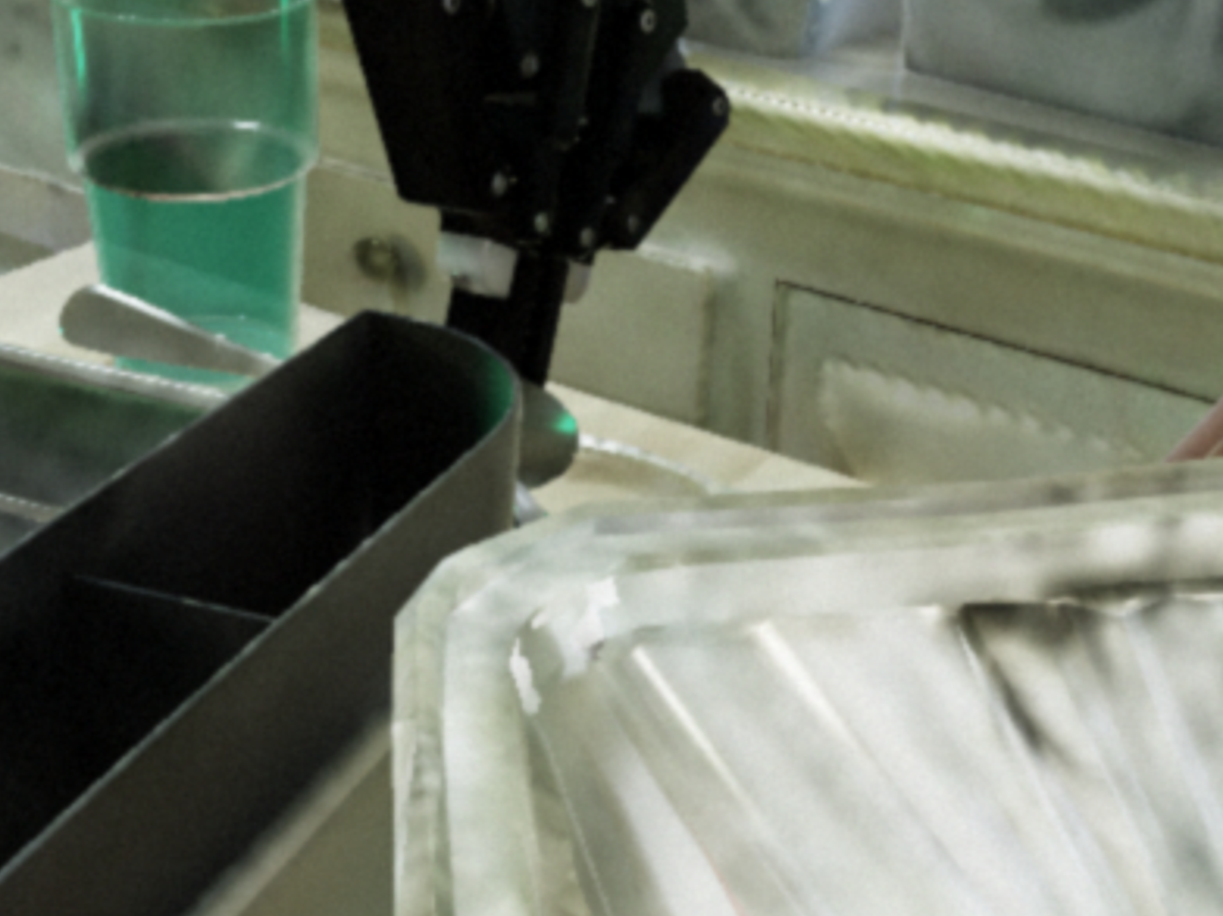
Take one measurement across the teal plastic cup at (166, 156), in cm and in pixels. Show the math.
Physical span ≈ 8.2 cm
Edge pixels: (65, 156), (319, 156)
Span in pixels = 319 - 65 = 254 px
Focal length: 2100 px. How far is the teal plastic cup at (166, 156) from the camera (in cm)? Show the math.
Depth = focal length * physical span / span in pixels = 2100 * 8.2 / 254 = 67.8 cm
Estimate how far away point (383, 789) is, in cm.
36.1
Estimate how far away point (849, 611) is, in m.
0.221
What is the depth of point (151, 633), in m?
0.355
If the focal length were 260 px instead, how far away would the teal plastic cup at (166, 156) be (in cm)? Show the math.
Depth = focal length * physical span / span in pixels = 260 * 8.2 / 254 = 8.4 cm
